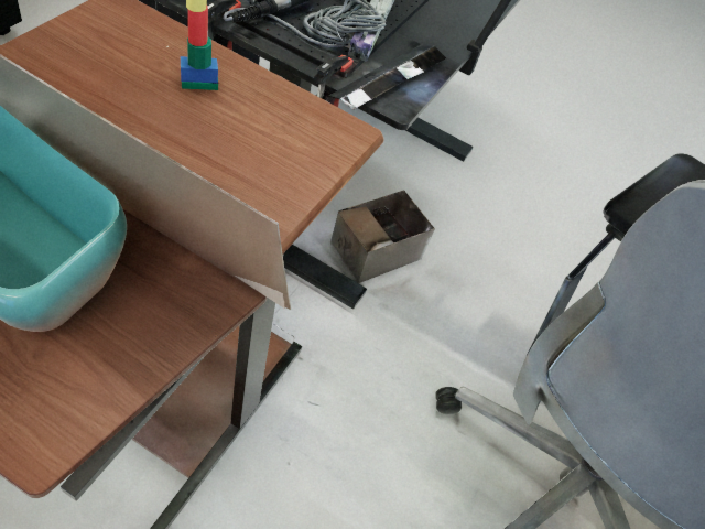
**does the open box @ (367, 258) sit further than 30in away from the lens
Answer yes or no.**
Yes

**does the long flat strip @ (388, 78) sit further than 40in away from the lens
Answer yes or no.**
Yes

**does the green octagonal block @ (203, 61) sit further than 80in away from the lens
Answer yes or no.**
No

